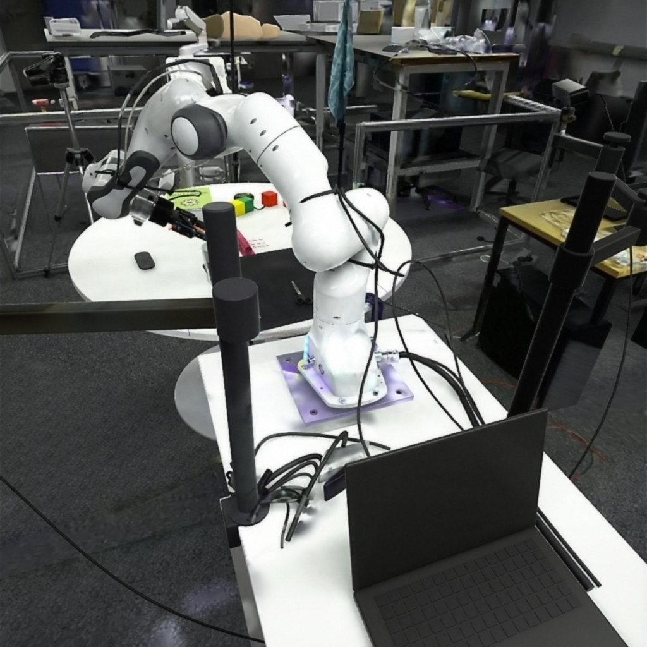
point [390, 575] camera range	738mm.
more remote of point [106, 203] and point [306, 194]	Point [106, 203].
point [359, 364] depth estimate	1017mm.
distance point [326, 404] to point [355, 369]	94mm.
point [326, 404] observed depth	1021mm.
